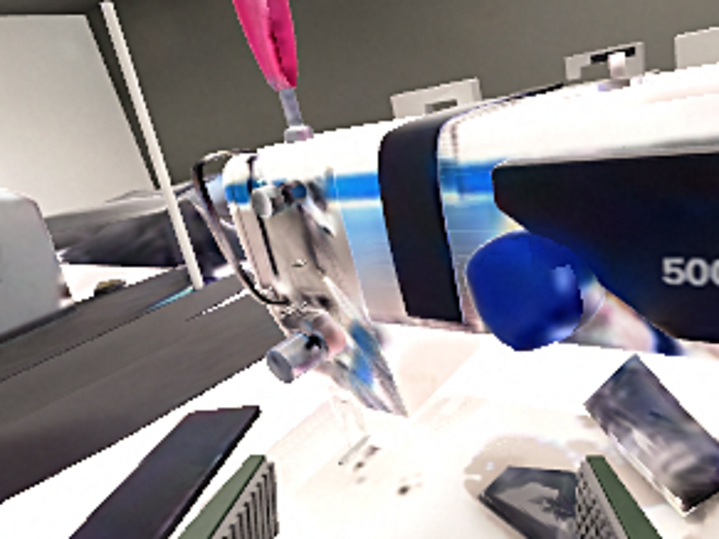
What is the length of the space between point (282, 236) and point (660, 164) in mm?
206

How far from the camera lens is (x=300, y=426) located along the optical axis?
1.512ft

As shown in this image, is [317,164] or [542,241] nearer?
[542,241]

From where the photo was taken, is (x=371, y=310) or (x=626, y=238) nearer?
(x=626, y=238)

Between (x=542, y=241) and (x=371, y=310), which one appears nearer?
(x=542, y=241)

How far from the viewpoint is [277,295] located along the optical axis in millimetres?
332

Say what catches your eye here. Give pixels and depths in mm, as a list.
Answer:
- black phone (139, 515): 397 mm

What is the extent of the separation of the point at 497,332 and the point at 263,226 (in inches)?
6.47

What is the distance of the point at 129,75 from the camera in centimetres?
94.4

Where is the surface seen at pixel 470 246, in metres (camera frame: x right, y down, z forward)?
(0.050, -0.010, 0.221)

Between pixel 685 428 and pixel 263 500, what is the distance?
28.3 cm

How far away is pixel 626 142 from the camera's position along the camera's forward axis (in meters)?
0.164

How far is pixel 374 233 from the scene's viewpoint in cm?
25.7

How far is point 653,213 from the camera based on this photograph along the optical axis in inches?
6.06

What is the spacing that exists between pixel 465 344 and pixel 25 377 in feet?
2.076

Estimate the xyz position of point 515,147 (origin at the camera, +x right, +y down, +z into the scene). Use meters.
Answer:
(0.061, -0.046, 0.193)

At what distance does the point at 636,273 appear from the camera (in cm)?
16.5

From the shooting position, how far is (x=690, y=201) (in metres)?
0.145
